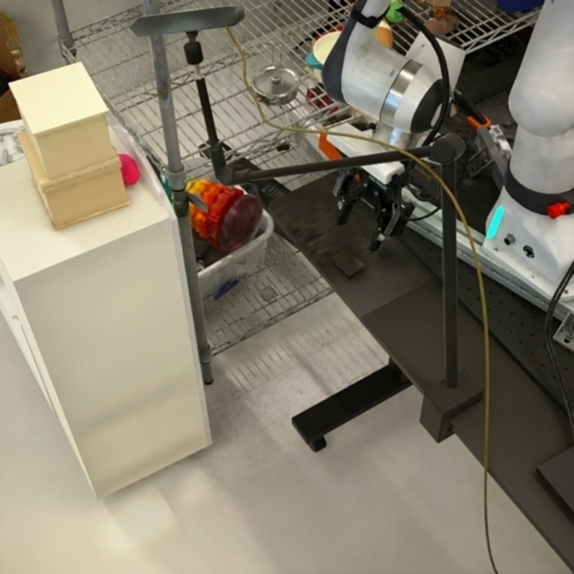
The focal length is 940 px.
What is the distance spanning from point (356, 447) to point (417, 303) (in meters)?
0.78

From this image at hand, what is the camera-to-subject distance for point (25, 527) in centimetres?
212.4

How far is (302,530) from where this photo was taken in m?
2.11

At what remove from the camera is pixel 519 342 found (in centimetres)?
147.8

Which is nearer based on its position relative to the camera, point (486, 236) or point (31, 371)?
point (486, 236)

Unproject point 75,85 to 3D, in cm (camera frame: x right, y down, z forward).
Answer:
(-32.5, -31.0, 144.7)

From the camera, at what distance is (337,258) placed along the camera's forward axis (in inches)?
62.52

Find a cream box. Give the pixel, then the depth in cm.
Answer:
(66, 120), 139.8 cm

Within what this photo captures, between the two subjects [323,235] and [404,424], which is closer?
[323,235]

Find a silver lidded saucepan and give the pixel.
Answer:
[264, 78]

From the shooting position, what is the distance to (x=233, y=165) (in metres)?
1.56

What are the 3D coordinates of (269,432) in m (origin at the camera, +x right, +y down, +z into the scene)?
(-0.042, 0.350, 2.265)

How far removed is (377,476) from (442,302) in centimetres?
76.6

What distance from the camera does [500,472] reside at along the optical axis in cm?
135.3

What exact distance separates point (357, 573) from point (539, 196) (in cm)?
100.5

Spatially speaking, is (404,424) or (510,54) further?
(510,54)

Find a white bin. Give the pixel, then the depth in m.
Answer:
[218,269], 2.276 m

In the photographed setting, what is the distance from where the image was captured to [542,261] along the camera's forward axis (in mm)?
1469

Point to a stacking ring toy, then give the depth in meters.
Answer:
(246, 219), 2.225 meters

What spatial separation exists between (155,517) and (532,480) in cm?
104.9

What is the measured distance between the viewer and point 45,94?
1.44 m
